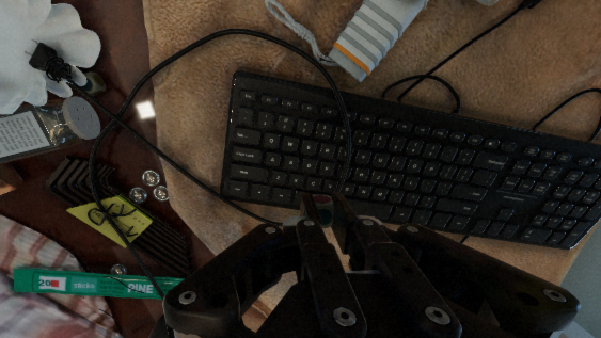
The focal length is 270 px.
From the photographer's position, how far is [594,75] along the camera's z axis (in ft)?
1.01

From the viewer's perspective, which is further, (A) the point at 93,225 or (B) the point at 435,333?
(A) the point at 93,225

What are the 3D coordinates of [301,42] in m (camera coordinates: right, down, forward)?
(-0.002, -0.113, 0.253)

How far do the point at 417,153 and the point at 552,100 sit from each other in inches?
5.93

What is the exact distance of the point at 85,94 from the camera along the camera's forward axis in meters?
0.22

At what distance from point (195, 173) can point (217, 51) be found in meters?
0.12

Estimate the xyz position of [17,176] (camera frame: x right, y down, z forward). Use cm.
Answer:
(-29.5, 0.8, 25.1)

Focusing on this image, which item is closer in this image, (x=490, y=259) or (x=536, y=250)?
(x=490, y=259)

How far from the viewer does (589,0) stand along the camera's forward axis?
0.934 feet

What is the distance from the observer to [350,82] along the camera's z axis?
0.28 m

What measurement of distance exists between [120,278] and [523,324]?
362mm

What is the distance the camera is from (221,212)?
28.9 cm

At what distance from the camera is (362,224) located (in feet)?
0.41

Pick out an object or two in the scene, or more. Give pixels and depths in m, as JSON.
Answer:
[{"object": "green strip", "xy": [96, 285], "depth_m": 0.289}, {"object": "black keyboard", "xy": [383, 177], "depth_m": 0.295}, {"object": "power cord", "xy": [51, 61], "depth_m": 0.218}]

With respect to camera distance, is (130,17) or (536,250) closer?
(130,17)

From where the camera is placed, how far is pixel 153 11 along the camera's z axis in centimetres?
23.7

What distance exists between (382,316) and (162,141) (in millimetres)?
262

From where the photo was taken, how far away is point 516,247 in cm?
37.1
